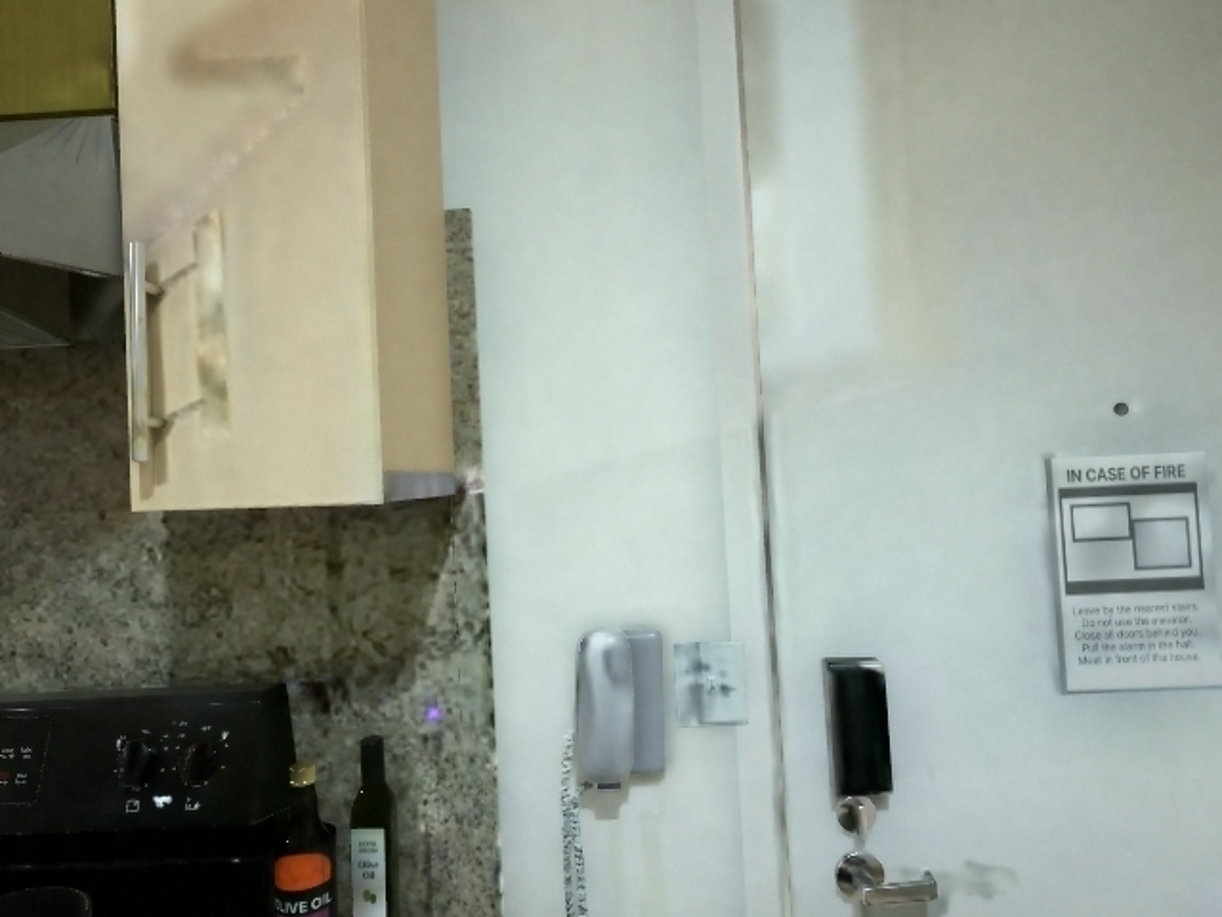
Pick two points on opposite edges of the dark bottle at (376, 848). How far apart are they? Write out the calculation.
Actual size ≈ 6.0 cm
Edges: (349, 849), (398, 848)
Apparent size = √((398 - 349)² + (849 - 848)²) = 49 px
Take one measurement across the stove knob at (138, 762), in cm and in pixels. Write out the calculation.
Actual size ≈ 5.7 cm
Edges: (138, 737), (138, 786)
Apparent size = 786 - 737 = 49 px
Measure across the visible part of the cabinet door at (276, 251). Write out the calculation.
Actual size ≈ 21.8 cm
Edges: (124, 256), (373, 248)
Apparent size = √((373 - 124)² + (256 - 248)²) = 249 px
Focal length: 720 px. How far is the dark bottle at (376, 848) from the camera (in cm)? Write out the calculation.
Distance = focal length · actual size / apparent size = 720 · 6.0 / 49 = 88.2 cm
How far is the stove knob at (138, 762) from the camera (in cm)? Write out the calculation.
Distance = focal length · actual size / apparent size = 720 · 5.7 / 49 = 83.8 cm
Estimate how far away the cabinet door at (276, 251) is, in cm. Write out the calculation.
Distance = focal length · actual size / apparent size = 720 · 21.8 / 249 = 63.0 cm
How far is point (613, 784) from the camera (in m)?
0.93
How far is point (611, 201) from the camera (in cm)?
99.7
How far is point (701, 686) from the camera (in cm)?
97.3
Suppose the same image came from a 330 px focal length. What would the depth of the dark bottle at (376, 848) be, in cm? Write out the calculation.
Distance = focal length · actual size / apparent size = 330 · 6.0 / 49 = 40.4 cm
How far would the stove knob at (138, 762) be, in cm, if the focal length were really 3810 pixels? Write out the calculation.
Distance = focal length · actual size / apparent size = 3810 · 5.7 / 49 = 443.2 cm
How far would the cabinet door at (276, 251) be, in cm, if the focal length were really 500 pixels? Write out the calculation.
Distance = focal length · actual size / apparent size = 500 · 21.8 / 249 = 43.8 cm
